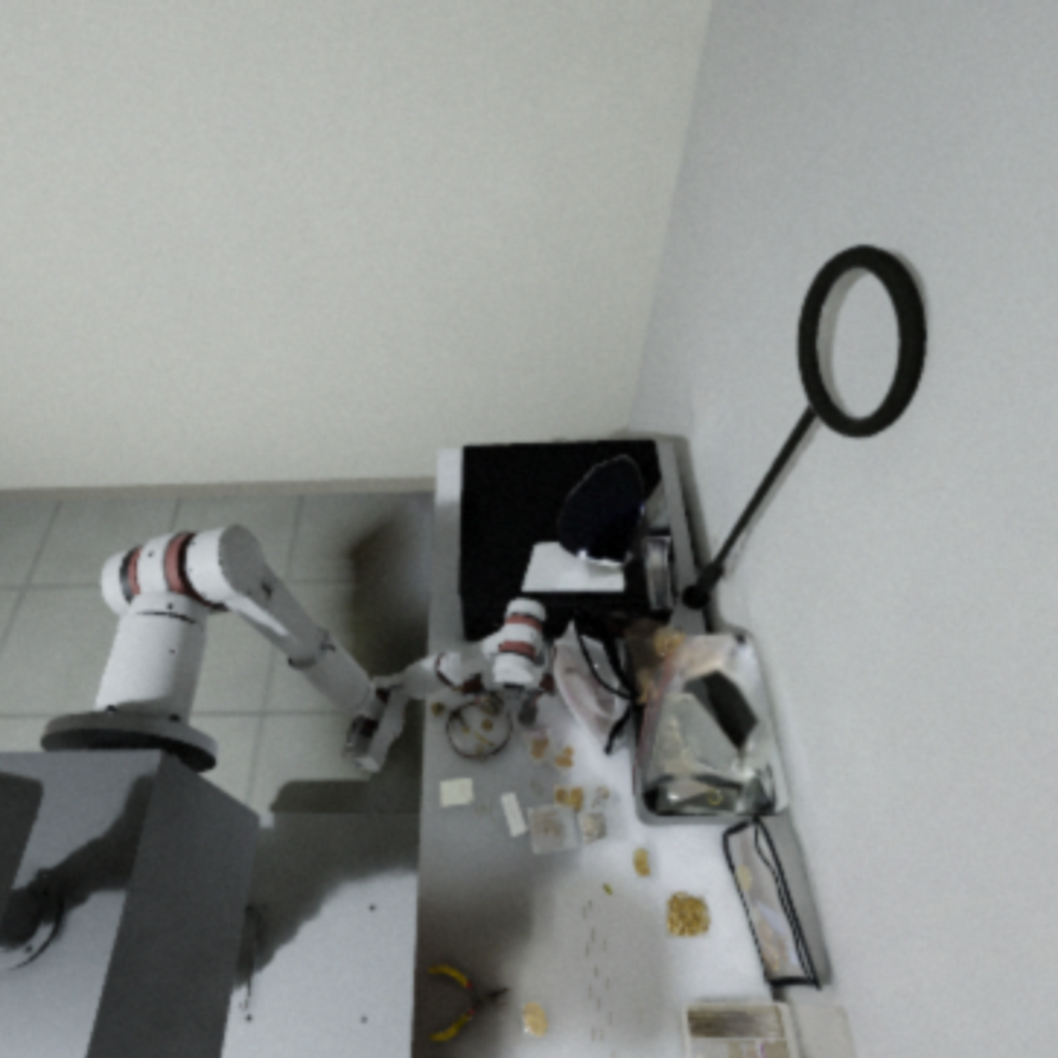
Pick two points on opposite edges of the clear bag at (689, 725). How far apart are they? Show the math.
Real span: about 11.2 cm
Opposite edges: (644, 717), (725, 732)
Apparent span = sqrt((725 - 644)^2 + (732 - 717)^2) = 82 px
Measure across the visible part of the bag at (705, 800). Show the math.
Real span: about 11.8 cm
Opposite edges: (659, 794), (749, 806)
Apparent span = sqrt((749 - 659)^2 + (806 - 794)^2) = 91 px
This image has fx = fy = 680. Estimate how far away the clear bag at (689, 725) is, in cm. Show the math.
Distance = focal length * real span / apparent span = 680 * 11.2 / 82 = 92.9 cm
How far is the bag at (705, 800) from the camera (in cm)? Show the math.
Distance = focal length * real span / apparent span = 680 * 11.8 / 91 = 88.2 cm
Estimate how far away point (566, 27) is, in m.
1.265
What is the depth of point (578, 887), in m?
1.057
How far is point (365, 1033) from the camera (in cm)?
126.8
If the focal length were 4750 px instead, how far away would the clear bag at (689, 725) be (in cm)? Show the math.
Distance = focal length * real span / apparent span = 4750 * 11.2 / 82 = 648.8 cm
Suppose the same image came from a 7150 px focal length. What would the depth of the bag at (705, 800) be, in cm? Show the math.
Distance = focal length * real span / apparent span = 7150 * 11.8 / 91 = 927.1 cm
